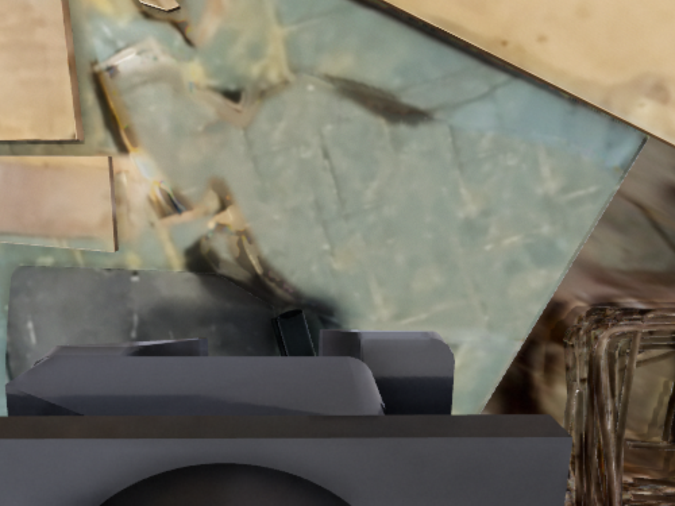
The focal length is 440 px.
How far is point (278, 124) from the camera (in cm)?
21.8
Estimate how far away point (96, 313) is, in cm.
22.9
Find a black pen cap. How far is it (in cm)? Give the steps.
Pixel: (284, 328)
Opposite edges: (276, 340), (309, 331)
Span in pixels = √((309 - 276)² + (340 - 331)²) = 34 px
Physical span ≈ 1.7 cm
Distance = focal length × physical span / span in pixels = 440 × 1.7 / 34 = 22.0 cm
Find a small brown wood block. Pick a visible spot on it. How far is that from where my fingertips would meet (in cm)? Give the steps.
Where the fingertips would meet: pixel (263, 351), depth ≈ 17.0 cm
Small brown wood block: pixel (43, 215), depth ≈ 21.9 cm
Forward = object depth - fingertip depth = 21.9 - 17.0 = 4.9 cm
Right of the fingertips ≈ -11.1 cm
Down from the fingertips ≈ -5.4 cm
Total distance = √(forward² + right² + down²) = √(4.9² + (-11.1)² + (-5.4)²) = 13.3 cm
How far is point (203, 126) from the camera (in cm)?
21.8
